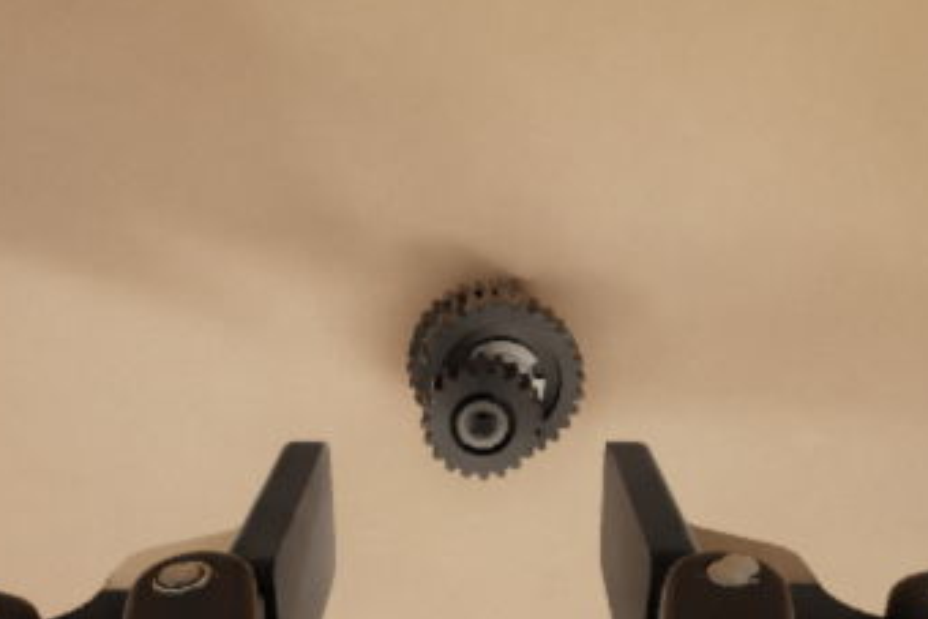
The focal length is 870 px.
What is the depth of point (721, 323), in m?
0.185
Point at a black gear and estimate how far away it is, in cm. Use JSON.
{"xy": [549, 339], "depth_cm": 16.3}
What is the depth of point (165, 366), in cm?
18.7
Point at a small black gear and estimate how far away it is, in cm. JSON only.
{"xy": [517, 421], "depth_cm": 15.8}
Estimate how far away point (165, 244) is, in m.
0.178
